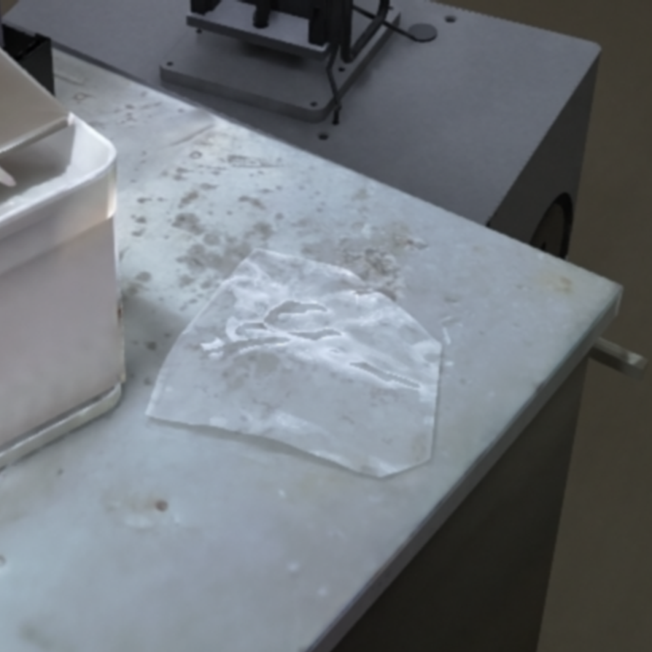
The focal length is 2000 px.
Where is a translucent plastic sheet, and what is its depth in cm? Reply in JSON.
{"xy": [274, 331], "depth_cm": 109.5}
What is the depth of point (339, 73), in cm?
185.0
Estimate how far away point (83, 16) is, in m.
1.967
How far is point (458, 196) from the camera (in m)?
1.739
